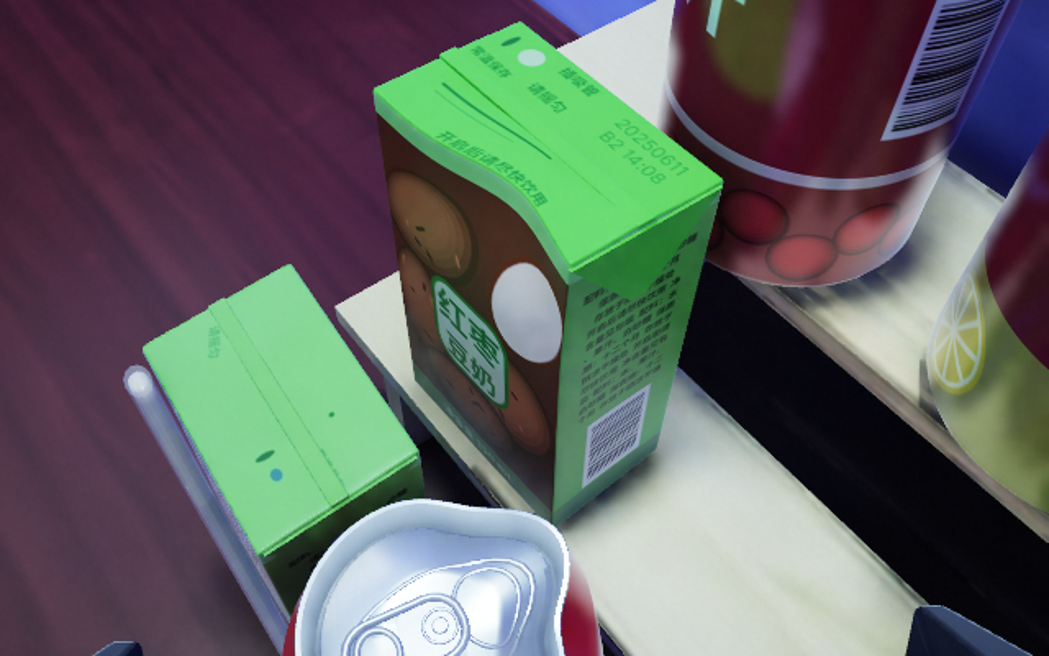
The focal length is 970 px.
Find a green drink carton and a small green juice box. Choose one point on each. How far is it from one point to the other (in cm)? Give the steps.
Green drink carton: at (599, 207), depth ≈ 18.0 cm
Small green juice box: at (254, 391), depth ≈ 22.4 cm
Gap across the image ≈ 8.5 cm
Depth gap = 22.4 - 18.0 = 4.4 cm
Distance = √(gap across the image² + depth gap²) = √(8.5² + 4.4²) = 9.6 cm
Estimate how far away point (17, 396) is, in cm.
34.7
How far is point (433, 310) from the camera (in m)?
0.24
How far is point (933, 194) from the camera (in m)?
0.25
